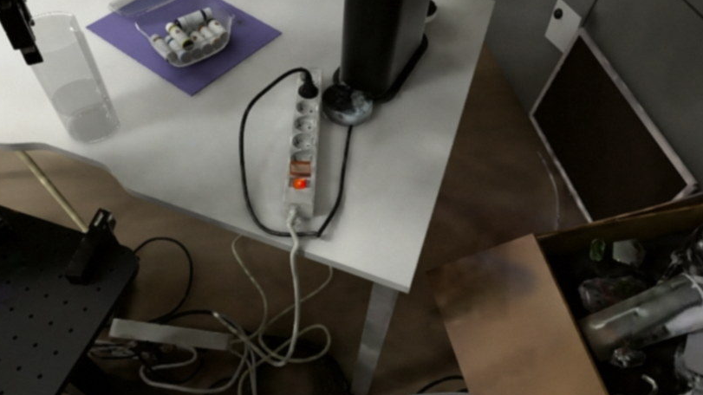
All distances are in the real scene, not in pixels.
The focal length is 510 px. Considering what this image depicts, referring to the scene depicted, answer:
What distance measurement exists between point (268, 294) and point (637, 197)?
1.097 metres

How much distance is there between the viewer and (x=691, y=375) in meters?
1.038

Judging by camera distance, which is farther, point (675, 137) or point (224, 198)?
point (675, 137)

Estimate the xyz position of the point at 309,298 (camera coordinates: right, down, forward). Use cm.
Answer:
(-12.5, 29.6, 155.0)

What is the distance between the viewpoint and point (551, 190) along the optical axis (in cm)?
184.0

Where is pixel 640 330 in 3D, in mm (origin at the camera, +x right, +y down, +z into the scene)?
(571, 260, 1043)

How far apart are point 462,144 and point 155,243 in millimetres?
1138

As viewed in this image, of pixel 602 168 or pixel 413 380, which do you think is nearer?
pixel 413 380

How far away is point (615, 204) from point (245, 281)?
3.709 feet

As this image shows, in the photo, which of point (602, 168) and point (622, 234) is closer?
point (622, 234)

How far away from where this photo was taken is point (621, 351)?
1.041 meters

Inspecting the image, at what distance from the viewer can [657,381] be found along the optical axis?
110.1 centimetres

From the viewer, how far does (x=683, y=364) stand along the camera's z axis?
3.399ft

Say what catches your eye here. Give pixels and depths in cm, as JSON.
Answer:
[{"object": "black appliance", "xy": [378, 72], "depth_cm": 92.7}, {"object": "leaning screen", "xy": [607, 131], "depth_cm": 153.6}]

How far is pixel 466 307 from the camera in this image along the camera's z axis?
108.1 centimetres

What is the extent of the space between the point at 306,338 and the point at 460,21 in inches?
37.23

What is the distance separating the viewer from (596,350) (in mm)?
1065

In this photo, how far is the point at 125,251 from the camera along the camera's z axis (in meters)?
0.738
